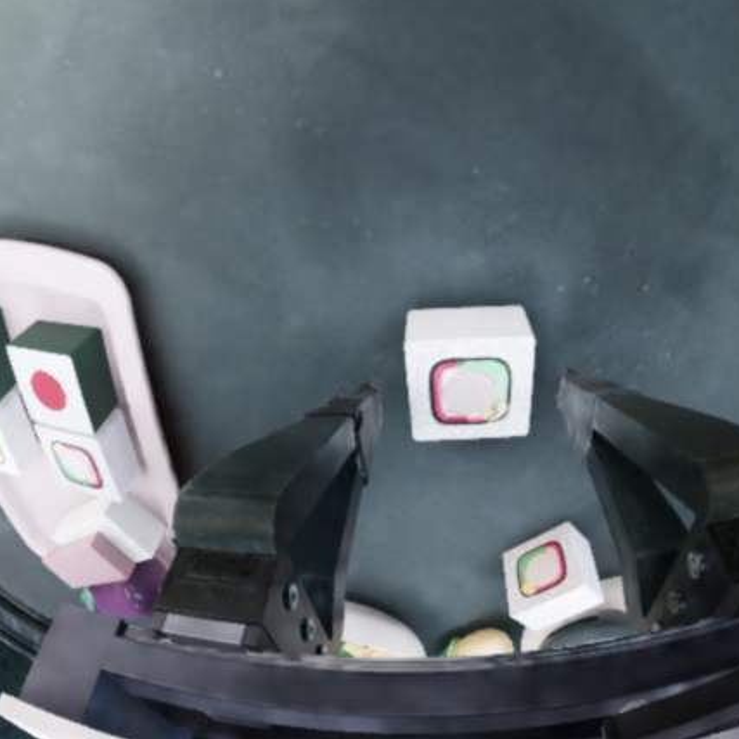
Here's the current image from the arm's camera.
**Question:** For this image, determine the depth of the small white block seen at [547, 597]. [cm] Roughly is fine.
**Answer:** 18 cm

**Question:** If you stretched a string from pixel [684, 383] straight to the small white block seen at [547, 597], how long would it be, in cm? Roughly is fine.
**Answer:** 10 cm

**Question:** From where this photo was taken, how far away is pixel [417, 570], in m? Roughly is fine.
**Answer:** 0.23 m

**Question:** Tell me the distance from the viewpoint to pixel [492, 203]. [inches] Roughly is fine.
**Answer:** 5 in

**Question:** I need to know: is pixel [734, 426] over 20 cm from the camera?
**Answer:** nope

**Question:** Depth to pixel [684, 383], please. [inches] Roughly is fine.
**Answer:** 6 in

